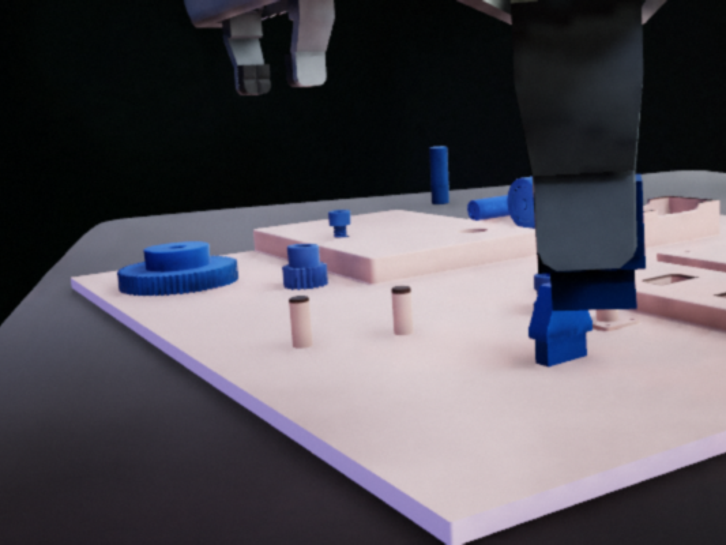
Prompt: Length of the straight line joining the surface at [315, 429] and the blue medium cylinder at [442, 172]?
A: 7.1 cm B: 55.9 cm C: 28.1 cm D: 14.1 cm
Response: B

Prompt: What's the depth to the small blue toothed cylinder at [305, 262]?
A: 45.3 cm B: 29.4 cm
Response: A

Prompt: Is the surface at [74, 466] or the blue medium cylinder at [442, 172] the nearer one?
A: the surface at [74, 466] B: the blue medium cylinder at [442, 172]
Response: A

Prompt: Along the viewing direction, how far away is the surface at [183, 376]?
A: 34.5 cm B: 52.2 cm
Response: A

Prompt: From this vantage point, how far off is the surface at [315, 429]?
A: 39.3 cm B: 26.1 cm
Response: B

